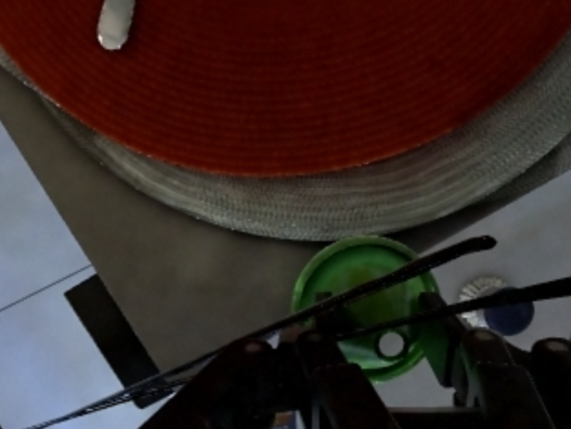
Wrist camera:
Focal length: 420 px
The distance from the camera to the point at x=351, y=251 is 194 millimeters.
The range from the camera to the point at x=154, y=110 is 241 millimeters.
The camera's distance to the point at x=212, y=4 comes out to 239 millimeters.
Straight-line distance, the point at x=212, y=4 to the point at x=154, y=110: 61 millimeters.
